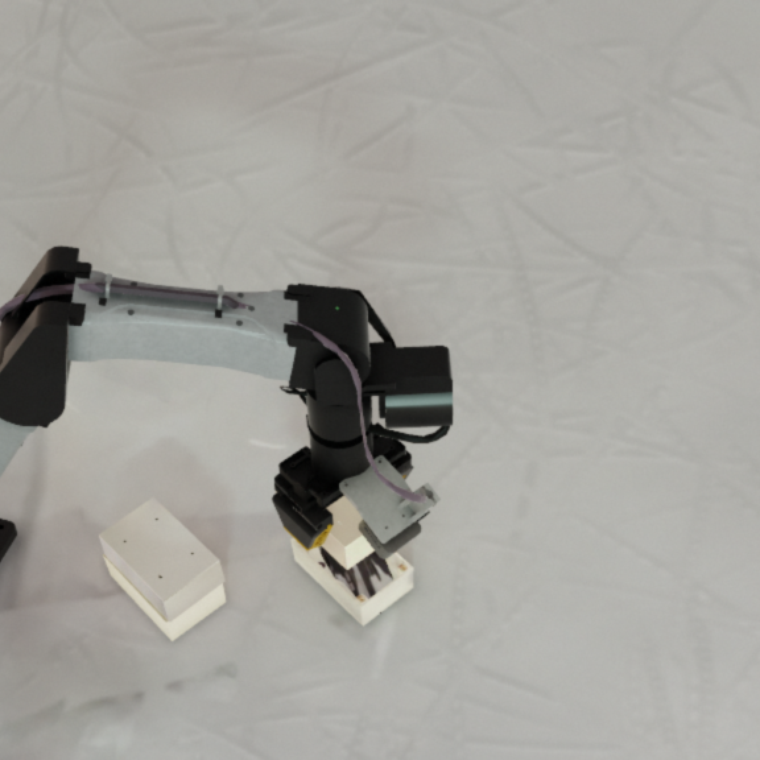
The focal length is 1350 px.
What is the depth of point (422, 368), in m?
1.15
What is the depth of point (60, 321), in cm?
104.1
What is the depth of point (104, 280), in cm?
108.4
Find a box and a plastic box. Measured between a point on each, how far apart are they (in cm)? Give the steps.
Box: pixel (176, 560), depth: about 131.1 cm
Plastic box: pixel (176, 631), depth: about 132.6 cm
Gap across the image: about 7.2 cm
Depth gap = 132.6 - 131.1 = 1.5 cm
Total distance = sqrt(gap across the image^2 + depth gap^2) = sqrt(7.2^2 + 1.5^2) = 7.4 cm
